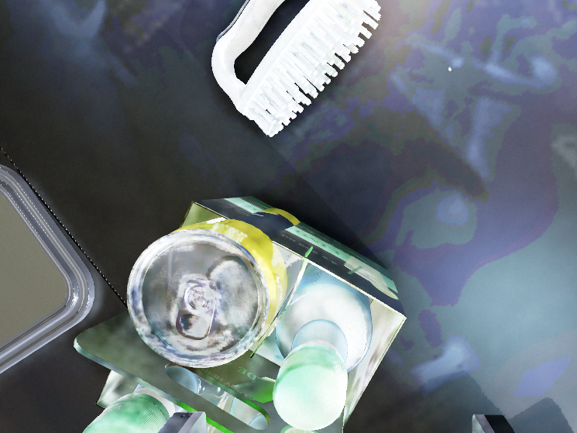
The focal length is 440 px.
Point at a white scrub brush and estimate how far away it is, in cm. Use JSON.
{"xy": [307, 56], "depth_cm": 25.7}
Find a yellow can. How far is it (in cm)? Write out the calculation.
Location: (217, 313)
Edges: (205, 221), (232, 360)
Apparent span = √((232 − 205)² + (360 − 221)²) = 142 px
Actual span ≈ 5.5 cm
Depth = focal length × actual span / apparent span = 440 × 5.5 / 142 = 17.0 cm
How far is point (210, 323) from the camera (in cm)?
16.8
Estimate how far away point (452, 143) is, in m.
0.301
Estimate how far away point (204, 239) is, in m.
0.166
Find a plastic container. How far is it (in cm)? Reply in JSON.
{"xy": [25, 317], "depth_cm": 31.7}
